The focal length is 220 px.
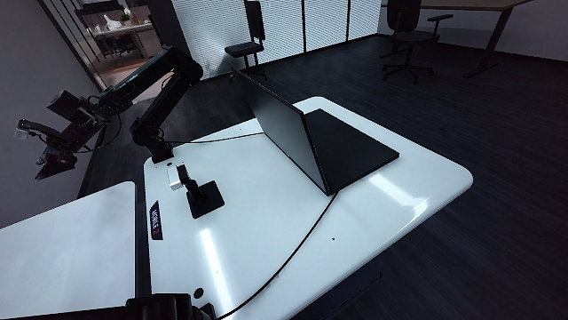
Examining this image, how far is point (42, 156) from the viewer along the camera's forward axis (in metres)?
0.612

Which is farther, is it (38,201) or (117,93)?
(38,201)

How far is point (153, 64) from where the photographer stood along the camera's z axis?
636mm

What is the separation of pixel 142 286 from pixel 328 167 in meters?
1.250

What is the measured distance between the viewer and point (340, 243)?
45.6cm

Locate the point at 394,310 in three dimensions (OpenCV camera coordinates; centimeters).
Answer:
(49.3, 67.1, 97.3)

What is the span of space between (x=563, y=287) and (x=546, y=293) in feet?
0.296

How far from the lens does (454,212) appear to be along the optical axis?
1.305 metres

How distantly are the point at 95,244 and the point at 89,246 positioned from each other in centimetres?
1.7

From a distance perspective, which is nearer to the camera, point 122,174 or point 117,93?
point 117,93

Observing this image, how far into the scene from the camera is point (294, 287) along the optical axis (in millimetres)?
402

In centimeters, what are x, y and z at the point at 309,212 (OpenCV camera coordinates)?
(6.1, 12.5, 52.6)

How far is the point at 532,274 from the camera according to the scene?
1020mm

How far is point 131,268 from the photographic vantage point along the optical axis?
0.561 m

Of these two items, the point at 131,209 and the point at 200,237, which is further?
the point at 131,209

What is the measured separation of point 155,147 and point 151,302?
559 millimetres

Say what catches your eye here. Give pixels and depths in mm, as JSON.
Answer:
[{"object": "laptop", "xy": [334, 152], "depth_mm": 658}]

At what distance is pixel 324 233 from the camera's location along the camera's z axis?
478 millimetres
